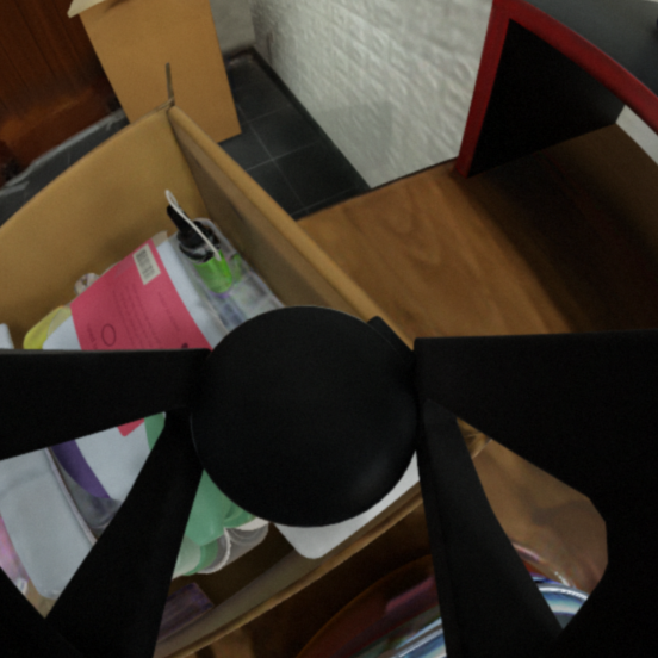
Q1. In this image, is the spot at (486,556) over 70 mm away from the camera? Reply YES or NO.
A1. NO

Q2. Where along the depth axis is the spot at (461,528), counting from the camera, in mm?
A2. 47 mm

Q3. How far into the scene is the spot at (353,430), counting from the camera, in mm?
A3. 62 mm

Q4. Farther one, the spot at (516,398) or the spot at (340,377)?
A4. The spot at (340,377)

Q5. Distance of the spot at (331,359) from camera < 100 mm? Reply YES or NO.
A5. YES

Q6. What's the distance to the spot at (340,516) from the camera position, in mm?
A6. 59 mm

Q7. Not the pixel distance, the real one: how far is the spot at (340,377) from the spot at (461,528), in mm?
A7. 32 mm

